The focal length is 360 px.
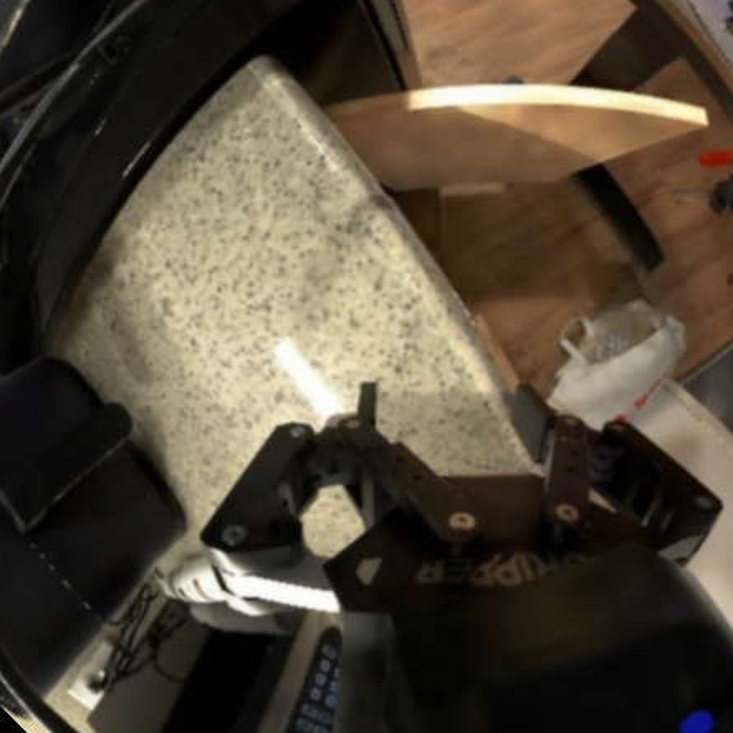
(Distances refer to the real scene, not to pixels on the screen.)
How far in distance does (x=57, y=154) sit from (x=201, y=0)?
15.7 cm

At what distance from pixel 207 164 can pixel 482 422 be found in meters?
0.24

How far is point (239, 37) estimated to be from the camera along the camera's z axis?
0.13 meters

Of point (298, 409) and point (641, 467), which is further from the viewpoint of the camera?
point (298, 409)

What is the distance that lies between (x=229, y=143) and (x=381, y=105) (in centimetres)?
14.4

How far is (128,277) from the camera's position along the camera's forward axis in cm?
23.7

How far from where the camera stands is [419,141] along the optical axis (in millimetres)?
355

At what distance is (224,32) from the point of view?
0.12 metres

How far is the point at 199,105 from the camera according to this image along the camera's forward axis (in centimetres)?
17.1

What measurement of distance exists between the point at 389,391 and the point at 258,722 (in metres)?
0.27

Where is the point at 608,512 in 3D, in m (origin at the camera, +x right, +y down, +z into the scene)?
(0.064, 0.040, 0.075)

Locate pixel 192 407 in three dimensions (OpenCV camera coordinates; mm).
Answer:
(-141, 34, 268)

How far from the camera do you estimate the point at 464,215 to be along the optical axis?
921 mm

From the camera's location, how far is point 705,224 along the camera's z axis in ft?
2.34

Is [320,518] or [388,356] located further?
[320,518]

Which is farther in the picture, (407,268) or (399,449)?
(407,268)

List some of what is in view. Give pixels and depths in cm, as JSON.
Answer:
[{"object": "air fryer", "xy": [78, 459], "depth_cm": 19.9}, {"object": "door", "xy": [480, 149], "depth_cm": 40.5}, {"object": "white plastic bag", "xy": [624, 399], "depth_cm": 74.4}]

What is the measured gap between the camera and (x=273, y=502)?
0.08 m
